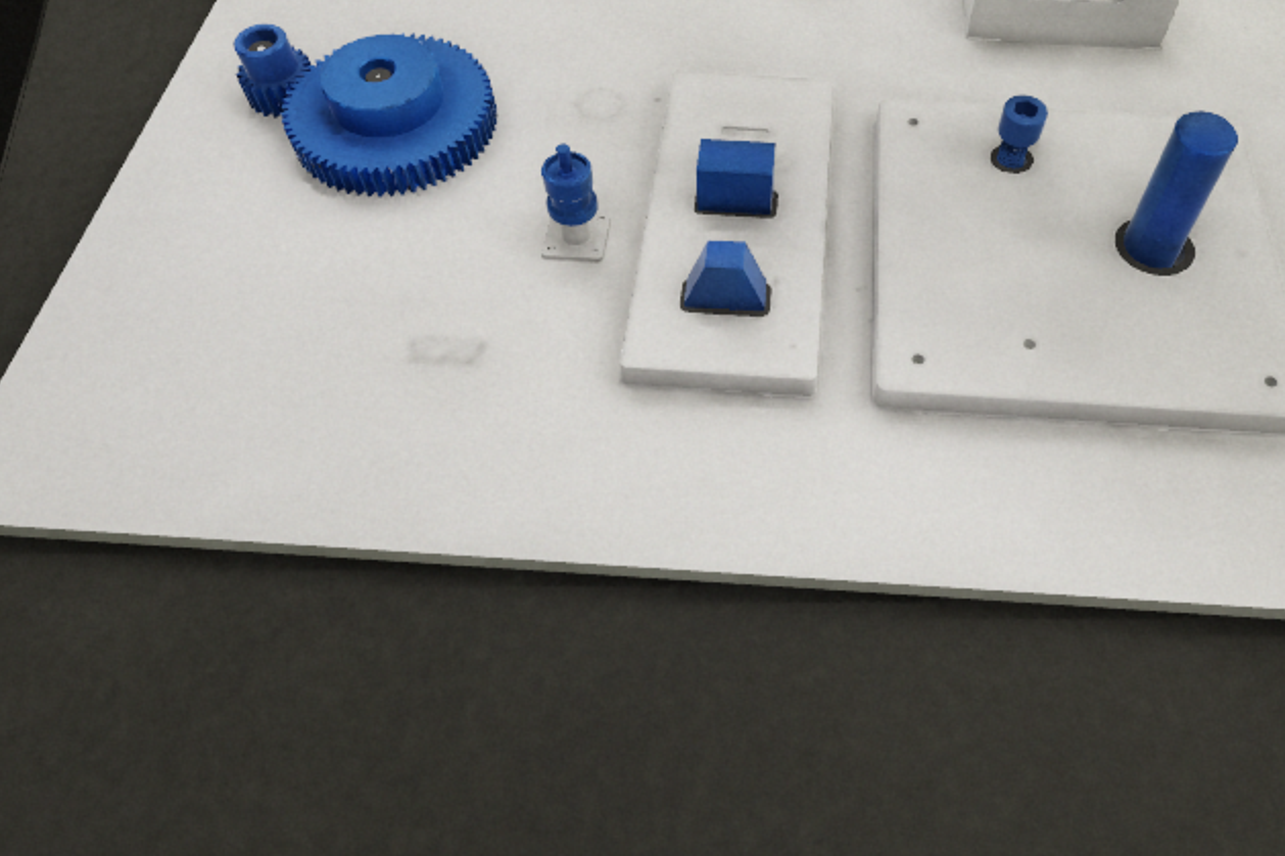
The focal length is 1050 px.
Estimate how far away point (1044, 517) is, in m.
0.258
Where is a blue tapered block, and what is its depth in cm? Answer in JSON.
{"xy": [728, 280], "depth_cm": 27.1}
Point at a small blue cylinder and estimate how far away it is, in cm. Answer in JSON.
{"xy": [1016, 115], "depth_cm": 29.7}
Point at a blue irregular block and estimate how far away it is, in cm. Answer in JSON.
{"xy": [742, 168], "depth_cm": 28.8}
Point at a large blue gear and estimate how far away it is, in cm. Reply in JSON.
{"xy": [329, 127], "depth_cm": 31.3}
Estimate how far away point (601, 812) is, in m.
0.224
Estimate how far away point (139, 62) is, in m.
0.353
